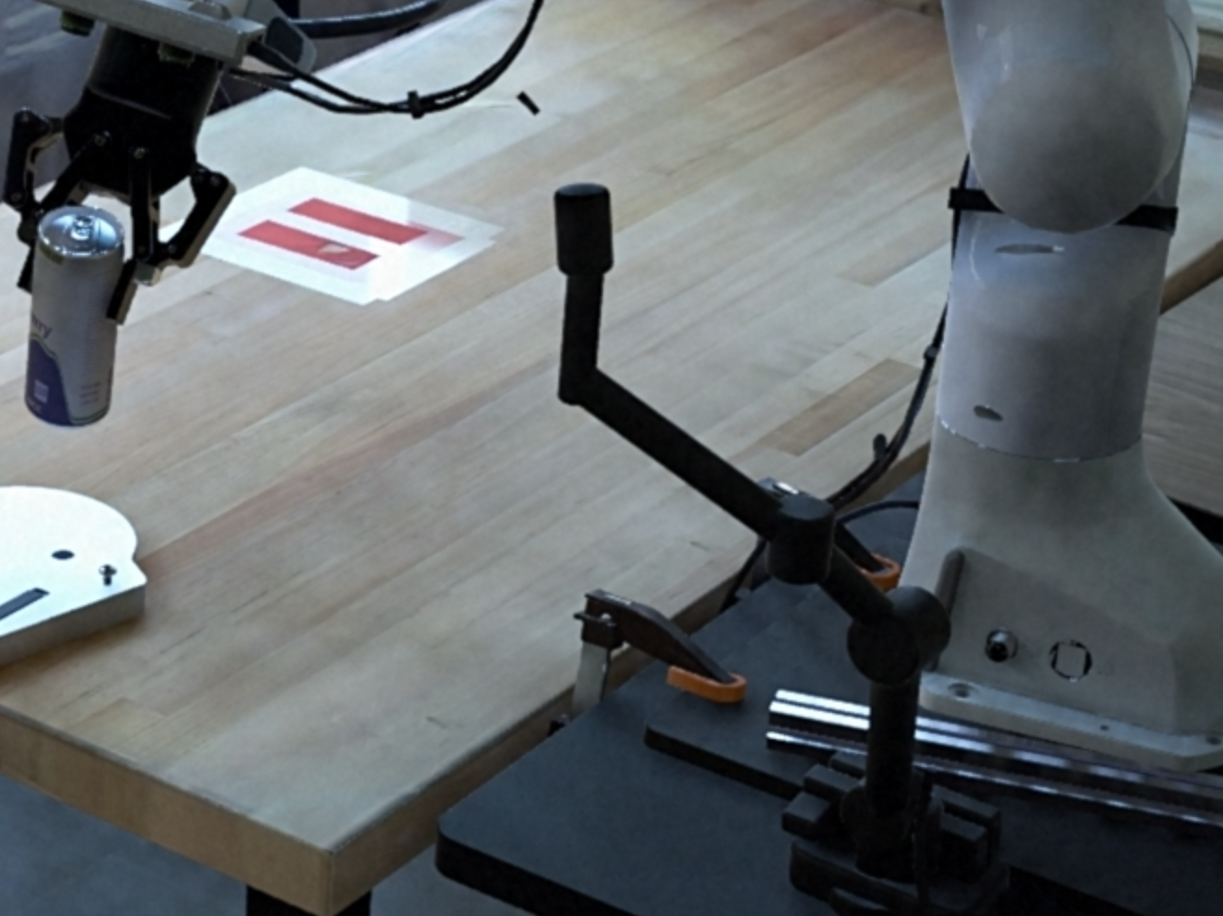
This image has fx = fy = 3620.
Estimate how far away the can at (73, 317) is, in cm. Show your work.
Real size ≈ 14.0 cm
Endpoints: (63, 429), (84, 205)
Apparent size = √((84 - 63)² + (429 - 205)²) = 225 px
Distance = focal length × real size / apparent size = 3620 × 14.0 / 225 = 225.2 cm
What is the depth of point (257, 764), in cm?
202.4
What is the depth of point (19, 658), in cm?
212.3
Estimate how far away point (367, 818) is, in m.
1.976
